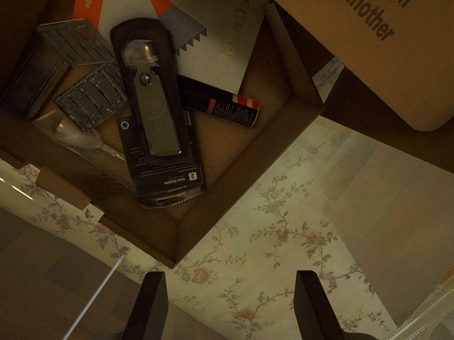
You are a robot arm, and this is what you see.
left shift needed to align gripper with the flat slotted cover seen at x=71, y=33?
yes
In a straight line, how far is pixel x=294, y=67 from the fingertips? Roughly is fine.
about 24cm
Would a 13cm advance of the TCP along its approach vector fall short of the flat slotted cover seen at x=71, y=33?
yes
Is 41cm more than the distance from the fingertips to pixel x=311, y=84?
yes
Pixel x=65, y=14 sits on which side of the fingers, left or right?
left
Is pixel x=65, y=14 still farther away than 60cm along the line the tool tip is pointing?
no
